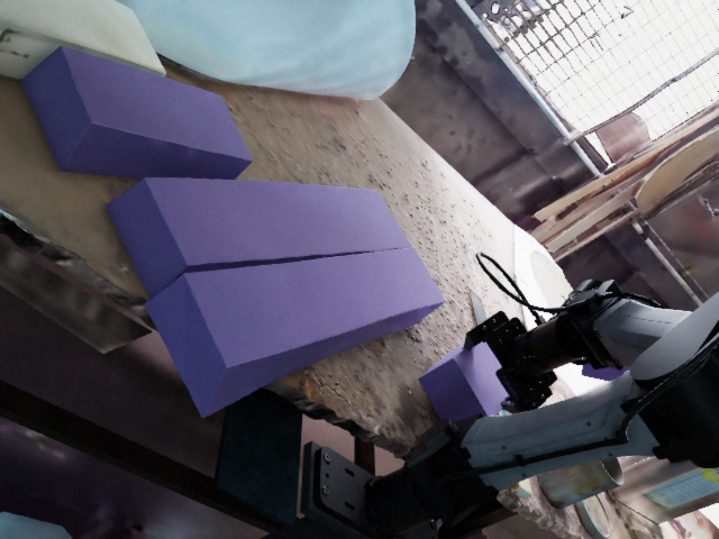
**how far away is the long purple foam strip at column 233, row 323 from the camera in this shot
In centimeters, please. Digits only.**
69.2

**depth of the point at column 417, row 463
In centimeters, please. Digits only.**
75.0

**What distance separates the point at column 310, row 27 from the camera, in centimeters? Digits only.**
104.0

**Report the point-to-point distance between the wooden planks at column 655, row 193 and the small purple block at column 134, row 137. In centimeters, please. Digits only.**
182.1

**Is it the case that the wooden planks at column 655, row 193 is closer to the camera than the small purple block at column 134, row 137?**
No.

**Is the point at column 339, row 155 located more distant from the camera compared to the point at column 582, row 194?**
No.

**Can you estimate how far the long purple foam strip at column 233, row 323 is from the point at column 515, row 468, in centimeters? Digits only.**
30.4

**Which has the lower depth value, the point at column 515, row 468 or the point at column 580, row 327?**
point at column 515, row 468

